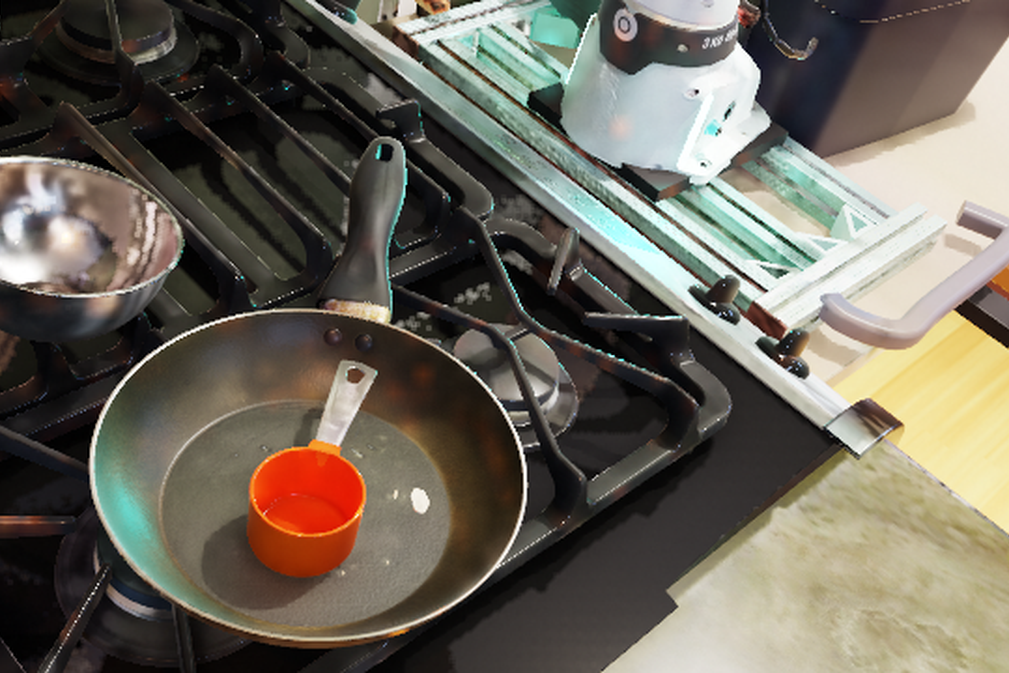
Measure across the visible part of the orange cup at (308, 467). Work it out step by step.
Real span ≈ 4.5 cm
Opposite edges: (261, 463), (358, 472)
Span in pixels = √((358 - 261)² + (472 - 463)²) = 97 px
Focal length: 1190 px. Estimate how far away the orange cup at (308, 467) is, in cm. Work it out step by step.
Depth = focal length · real span / span in pixels = 1190 · 4.5 / 97 = 55.2 cm
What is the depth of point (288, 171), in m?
0.874
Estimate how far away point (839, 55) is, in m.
1.125
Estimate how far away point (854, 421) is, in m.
0.809
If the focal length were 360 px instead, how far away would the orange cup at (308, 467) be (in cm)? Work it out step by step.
Depth = focal length · real span / span in pixels = 360 · 4.5 / 97 = 16.7 cm
